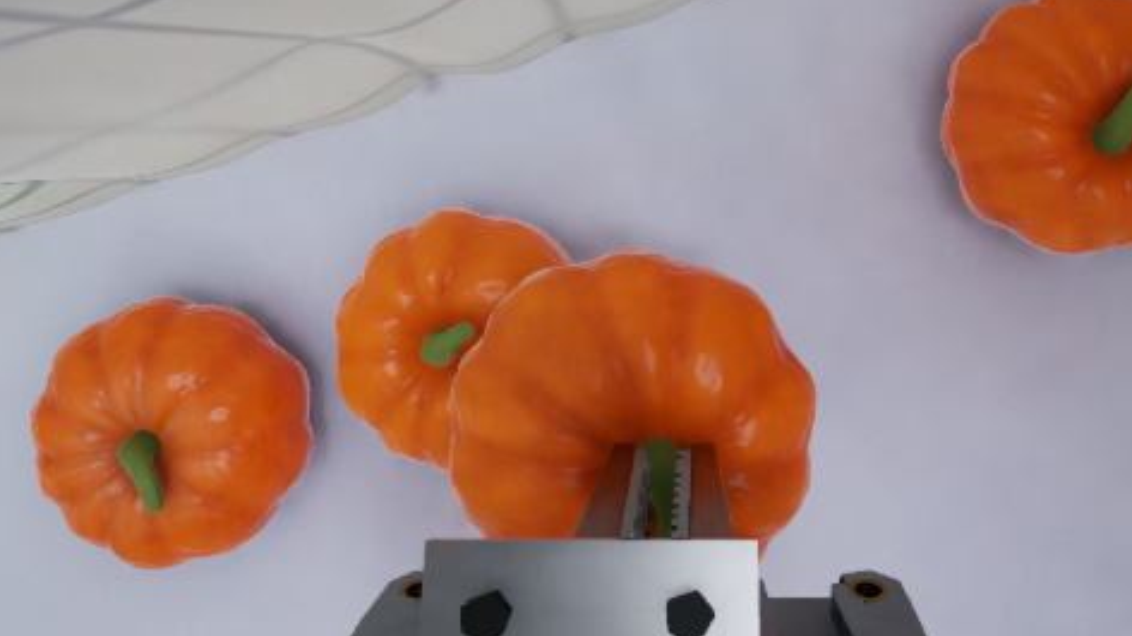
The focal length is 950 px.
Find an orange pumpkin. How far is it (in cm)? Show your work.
Location: (154, 476)
Edges: (74, 336), (263, 525)
Apparent span = √((263 − 74)² + (525 − 336)²) = 267 px
Physical span ≈ 8.4 cm
Depth = focal length × physical span / apparent span = 950 × 8.4 / 267 = 29.9 cm
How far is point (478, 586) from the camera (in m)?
0.08
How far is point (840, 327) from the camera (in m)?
0.34
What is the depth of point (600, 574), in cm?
7.7
